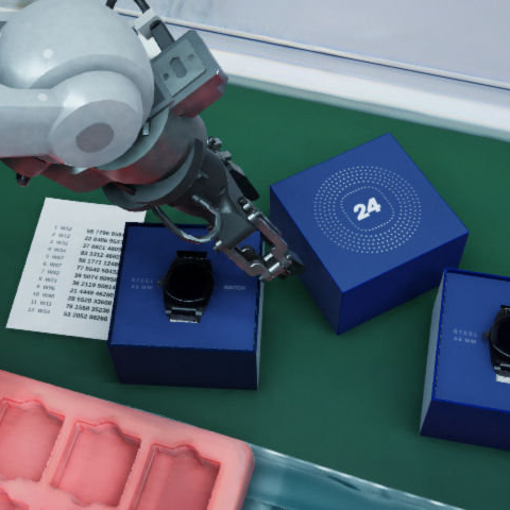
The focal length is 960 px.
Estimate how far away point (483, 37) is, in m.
1.031
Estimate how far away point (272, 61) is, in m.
1.020
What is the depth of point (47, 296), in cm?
88.4
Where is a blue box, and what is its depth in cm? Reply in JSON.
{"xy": [465, 370], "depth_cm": 74.9}
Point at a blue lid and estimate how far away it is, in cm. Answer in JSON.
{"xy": [367, 255], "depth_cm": 80.4}
